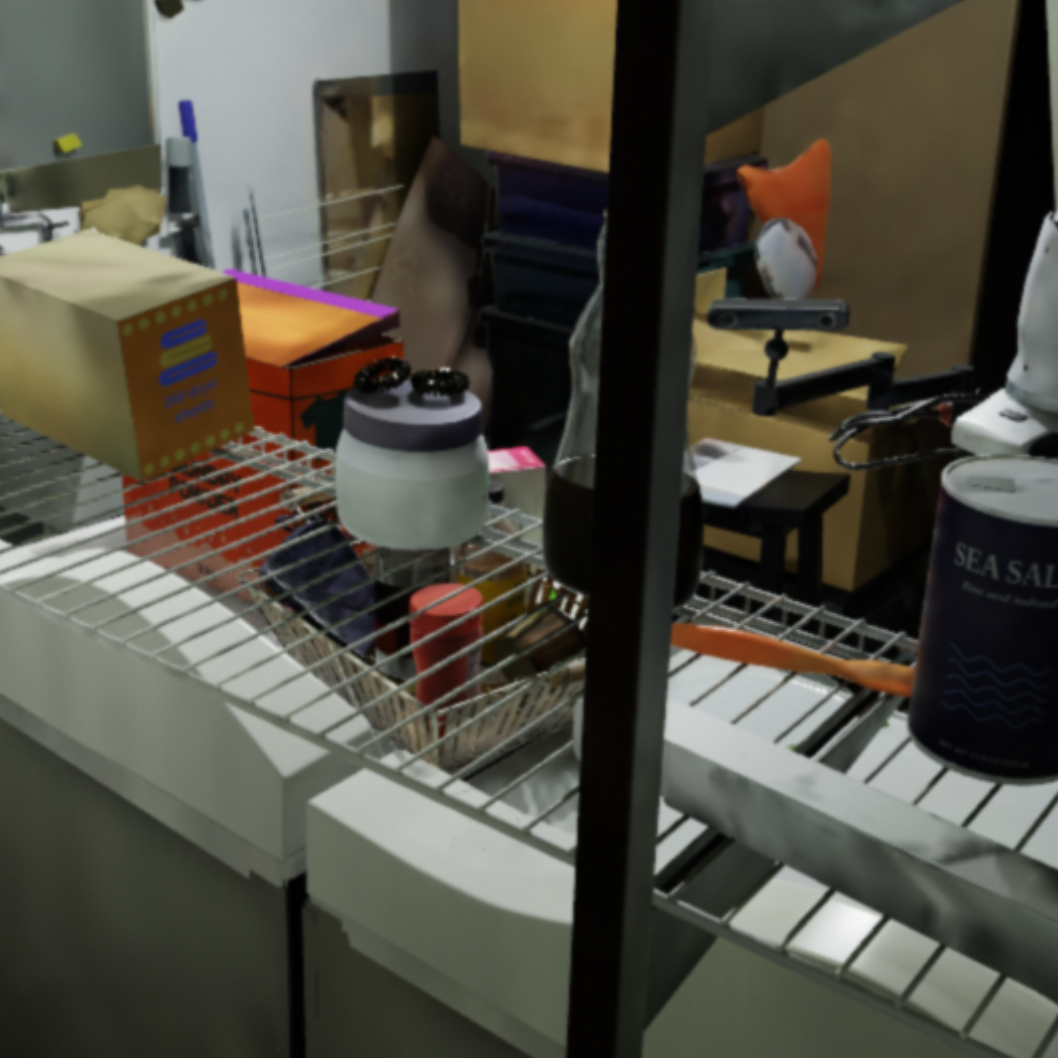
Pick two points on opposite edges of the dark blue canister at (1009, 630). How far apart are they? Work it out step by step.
Actual size ≈ 15.9 cm
Edge pixels: (981, 780), (1043, 457)
Size in pixels = √((1043 - 981)² + (780 - 457)²) = 329 px
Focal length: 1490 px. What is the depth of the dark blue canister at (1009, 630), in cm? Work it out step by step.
Distance from the camera = focal length · actual size / size in pixels = 1490 · 15.9 / 329 = 72.0 cm
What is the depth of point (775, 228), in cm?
290.1
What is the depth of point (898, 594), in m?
3.073
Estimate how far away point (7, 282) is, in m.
1.064
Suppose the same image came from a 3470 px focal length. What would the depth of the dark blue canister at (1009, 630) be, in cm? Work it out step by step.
Distance from the camera = focal length · actual size / size in pixels = 3470 · 15.9 / 329 = 167.7 cm
